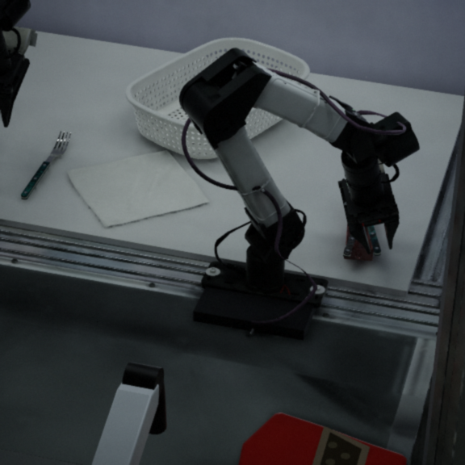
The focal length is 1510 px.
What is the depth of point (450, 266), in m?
2.043
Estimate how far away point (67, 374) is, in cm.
228.0
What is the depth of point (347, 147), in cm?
235.5
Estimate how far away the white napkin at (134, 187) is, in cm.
282.6
